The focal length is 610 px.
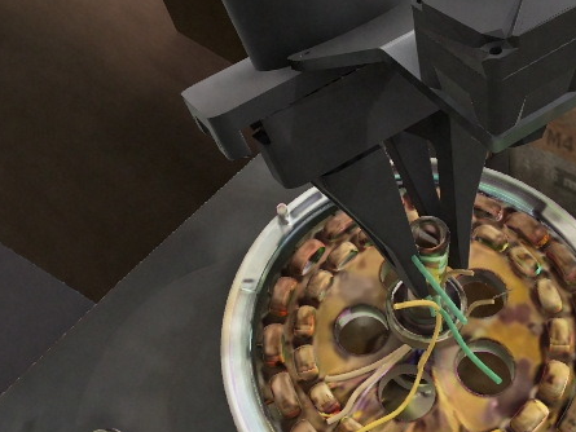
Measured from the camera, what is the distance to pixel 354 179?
174mm

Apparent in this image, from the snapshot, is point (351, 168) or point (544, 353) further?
point (544, 353)

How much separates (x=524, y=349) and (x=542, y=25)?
0.21 metres

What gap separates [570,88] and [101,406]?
0.33 meters

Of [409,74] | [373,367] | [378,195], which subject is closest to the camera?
[409,74]

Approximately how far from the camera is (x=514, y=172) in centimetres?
34.7

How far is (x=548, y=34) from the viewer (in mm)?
97

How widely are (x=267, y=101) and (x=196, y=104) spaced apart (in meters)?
0.03

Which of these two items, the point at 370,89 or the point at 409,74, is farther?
the point at 370,89

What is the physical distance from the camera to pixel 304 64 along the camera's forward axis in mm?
159

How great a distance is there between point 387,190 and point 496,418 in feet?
0.46

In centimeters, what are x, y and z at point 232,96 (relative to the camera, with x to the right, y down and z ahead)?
(-1.5, -3.3, 17.4)

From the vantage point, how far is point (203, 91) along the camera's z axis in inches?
7.88

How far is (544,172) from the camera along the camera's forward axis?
323 millimetres

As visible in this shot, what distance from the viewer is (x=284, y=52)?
6.86 inches

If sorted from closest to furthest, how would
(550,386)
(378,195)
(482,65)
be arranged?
(482,65) → (378,195) → (550,386)

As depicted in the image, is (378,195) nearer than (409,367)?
Yes

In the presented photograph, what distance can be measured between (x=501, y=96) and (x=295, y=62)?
74 millimetres

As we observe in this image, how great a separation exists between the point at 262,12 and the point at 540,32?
92 millimetres

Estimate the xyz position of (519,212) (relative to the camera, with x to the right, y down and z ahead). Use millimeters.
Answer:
(120, -2, 310)

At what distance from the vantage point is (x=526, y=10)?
0.10m

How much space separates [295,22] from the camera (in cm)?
16.8

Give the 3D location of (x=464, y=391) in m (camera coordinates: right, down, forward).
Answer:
(0.080, 0.079, 0.272)
